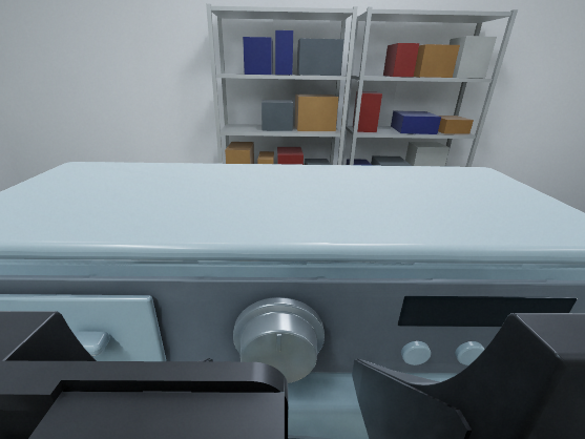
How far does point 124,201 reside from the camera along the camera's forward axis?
19.0cm

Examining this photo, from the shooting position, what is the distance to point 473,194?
0.711 feet

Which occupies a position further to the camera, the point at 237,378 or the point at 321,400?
the point at 321,400

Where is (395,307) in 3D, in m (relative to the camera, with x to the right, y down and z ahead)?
(0.055, 0.047, 0.165)

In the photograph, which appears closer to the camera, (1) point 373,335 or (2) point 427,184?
(1) point 373,335

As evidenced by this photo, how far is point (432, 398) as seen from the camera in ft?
0.258

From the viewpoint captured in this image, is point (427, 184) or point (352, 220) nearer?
point (352, 220)

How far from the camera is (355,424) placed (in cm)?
18.6

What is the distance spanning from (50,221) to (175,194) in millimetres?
69

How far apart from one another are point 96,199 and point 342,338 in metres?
0.174

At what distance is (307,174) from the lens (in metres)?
0.247

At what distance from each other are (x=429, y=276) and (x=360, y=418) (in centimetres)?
9.6

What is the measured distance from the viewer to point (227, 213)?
17.8 cm

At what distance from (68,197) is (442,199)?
0.243 m

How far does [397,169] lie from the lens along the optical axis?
0.267m

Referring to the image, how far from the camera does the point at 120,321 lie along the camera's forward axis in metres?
0.158

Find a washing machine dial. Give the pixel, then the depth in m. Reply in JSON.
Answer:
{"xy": [292, 352], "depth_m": 0.151}

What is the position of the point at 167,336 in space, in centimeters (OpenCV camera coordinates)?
(-7.0, 6.6, 16.9)
